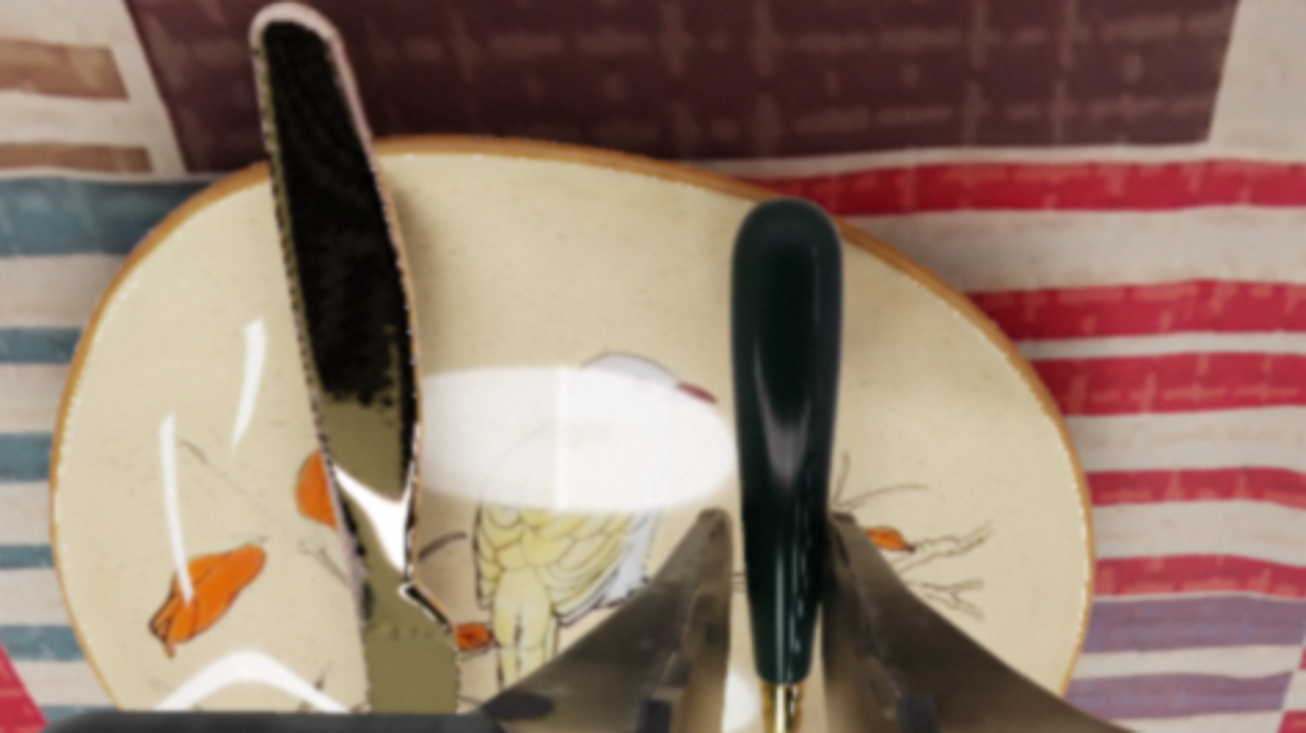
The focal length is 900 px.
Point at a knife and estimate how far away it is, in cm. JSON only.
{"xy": [315, 117], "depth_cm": 12.6}
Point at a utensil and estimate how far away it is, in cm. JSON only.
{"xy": [770, 279], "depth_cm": 11.3}
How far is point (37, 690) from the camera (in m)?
0.226
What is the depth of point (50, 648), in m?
0.219
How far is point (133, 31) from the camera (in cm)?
15.0
